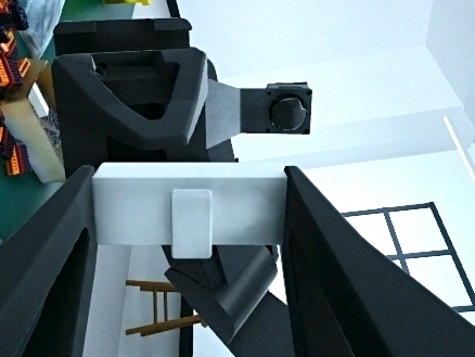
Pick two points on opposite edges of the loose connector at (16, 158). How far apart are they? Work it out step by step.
Real size ≈ 3.4 cm
Opposite edges: (14, 145), (19, 173)
Size in the image = √((19 - 14)² + (173 - 145)²) = 28 px
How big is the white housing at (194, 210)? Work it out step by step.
Real size ≈ 4.7 cm
Opposite edges: (93, 210), (285, 210)
Size in the image = 285 - 93 = 192 px
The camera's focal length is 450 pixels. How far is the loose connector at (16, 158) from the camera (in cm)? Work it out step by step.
Distance from the camera = focal length × real size / size in the image = 450 × 3.4 / 28 = 54.6 cm
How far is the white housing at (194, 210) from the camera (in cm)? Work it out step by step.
Distance from the camera = focal length × real size / size in the image = 450 × 4.7 / 192 = 11.0 cm
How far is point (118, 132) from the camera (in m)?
0.146
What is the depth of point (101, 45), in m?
0.214
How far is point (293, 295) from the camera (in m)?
0.102
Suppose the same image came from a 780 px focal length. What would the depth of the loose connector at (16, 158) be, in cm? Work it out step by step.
Distance from the camera = focal length × real size / size in the image = 780 × 3.4 / 28 = 94.7 cm
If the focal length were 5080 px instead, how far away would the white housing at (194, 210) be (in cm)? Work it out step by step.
Distance from the camera = focal length × real size / size in the image = 5080 × 4.7 / 192 = 124.4 cm
